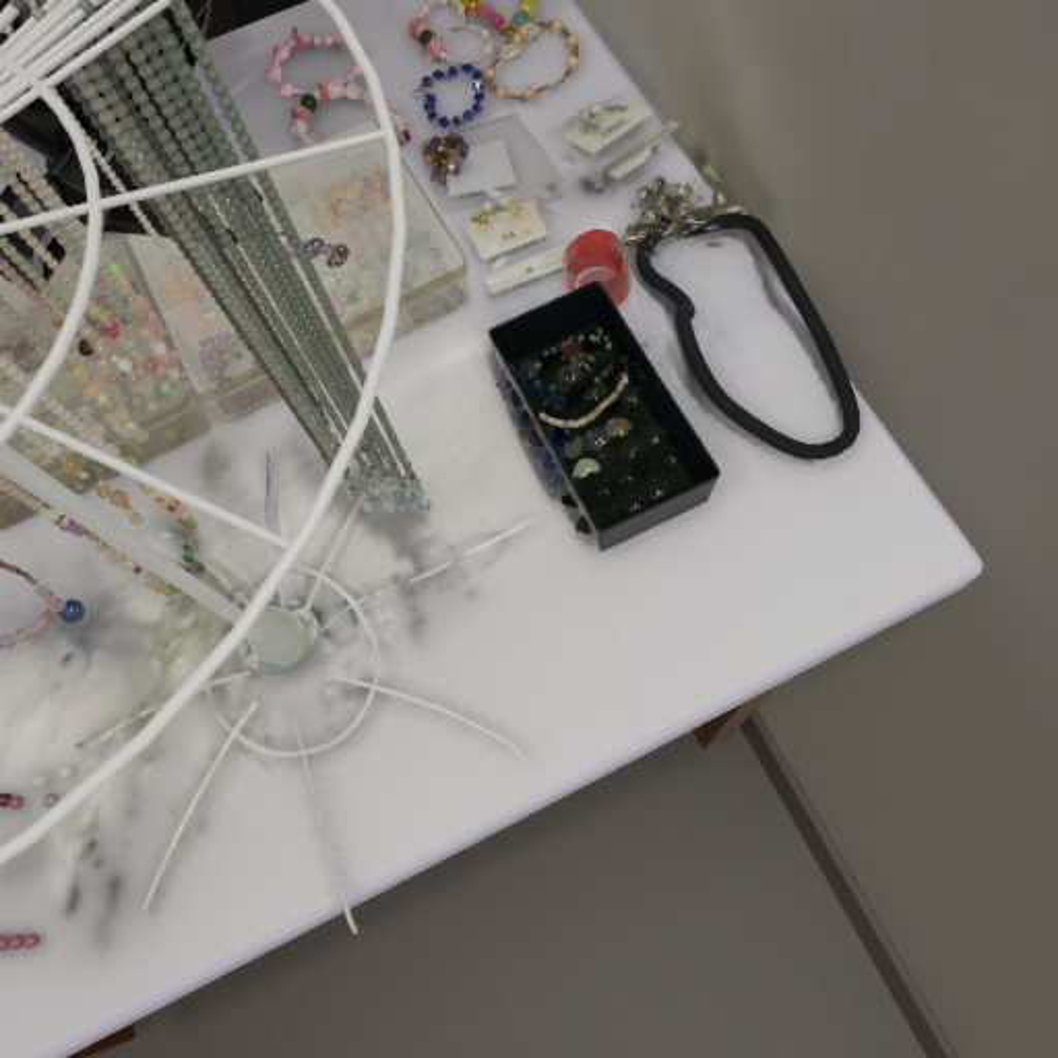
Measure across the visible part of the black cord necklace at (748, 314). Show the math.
Real size ≈ 8.0 cm
Edge pixels: (684, 349), (803, 285)
Apparent size = √((803 - 684)² + (349 - 285)²) = 135 px
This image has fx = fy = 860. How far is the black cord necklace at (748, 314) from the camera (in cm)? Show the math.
Distance = focal length · real size / apparent size = 860 · 8.0 / 135 = 51.0 cm
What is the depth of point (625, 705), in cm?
44.0
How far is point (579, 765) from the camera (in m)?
0.431
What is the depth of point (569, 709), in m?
0.441
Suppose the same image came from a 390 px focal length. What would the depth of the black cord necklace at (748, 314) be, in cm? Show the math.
Distance = focal length · real size / apparent size = 390 · 8.0 / 135 = 23.1 cm
